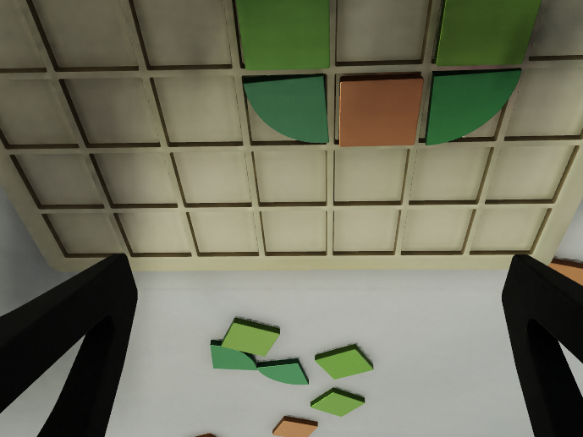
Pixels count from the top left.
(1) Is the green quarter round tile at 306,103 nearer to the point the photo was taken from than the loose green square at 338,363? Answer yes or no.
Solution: Yes.
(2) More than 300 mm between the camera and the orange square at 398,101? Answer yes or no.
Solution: No.
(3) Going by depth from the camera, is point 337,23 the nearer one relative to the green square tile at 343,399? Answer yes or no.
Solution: Yes.
